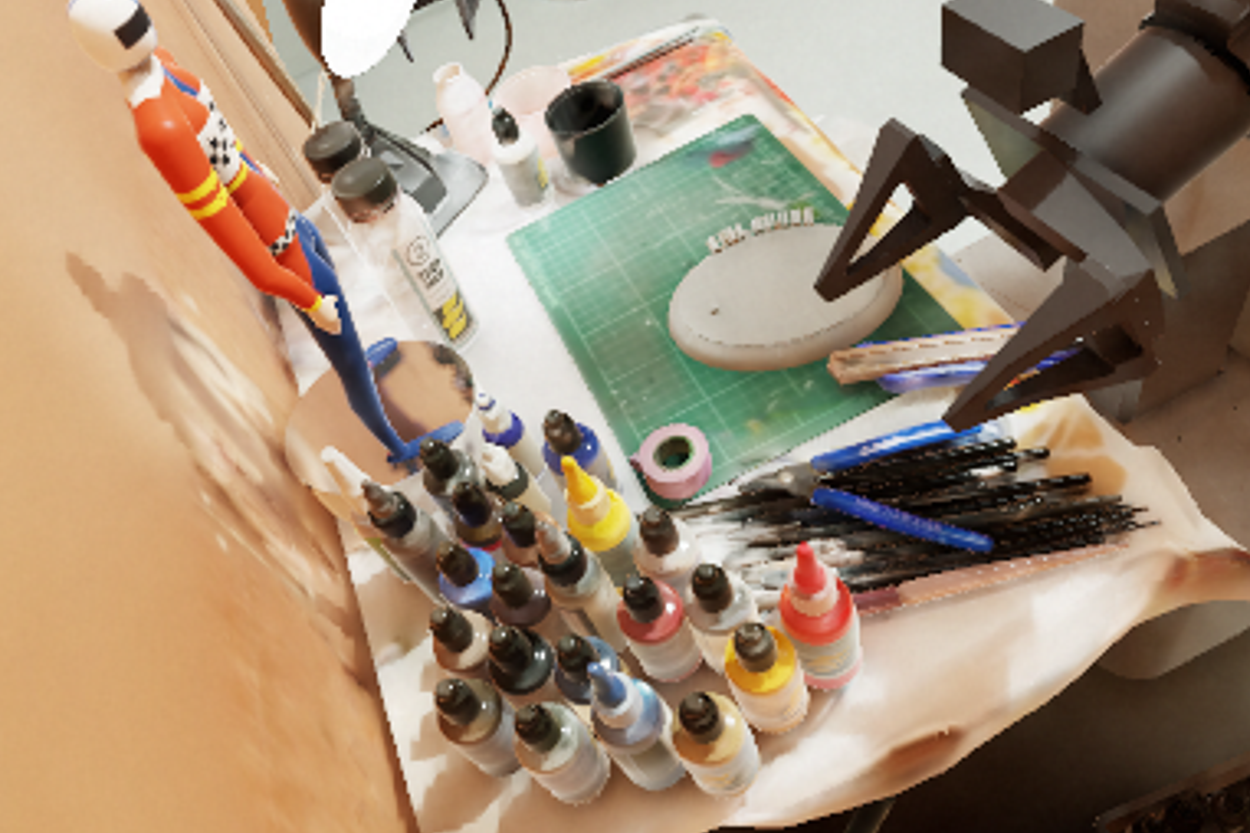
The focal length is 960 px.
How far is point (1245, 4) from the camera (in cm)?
33.5
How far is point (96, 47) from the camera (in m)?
0.399
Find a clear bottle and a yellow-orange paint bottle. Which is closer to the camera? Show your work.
Clear bottle: pixel (421, 300), depth ~ 65.8 cm
Yellow-orange paint bottle: pixel (775, 687), depth ~ 44.1 cm
Comparison: 44.1 < 65.8
Answer: yellow-orange paint bottle
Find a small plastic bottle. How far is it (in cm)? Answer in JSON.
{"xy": [457, 109], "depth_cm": 77.7}
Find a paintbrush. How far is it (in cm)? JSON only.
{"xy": [874, 582], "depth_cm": 50.7}
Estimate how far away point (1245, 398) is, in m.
0.989
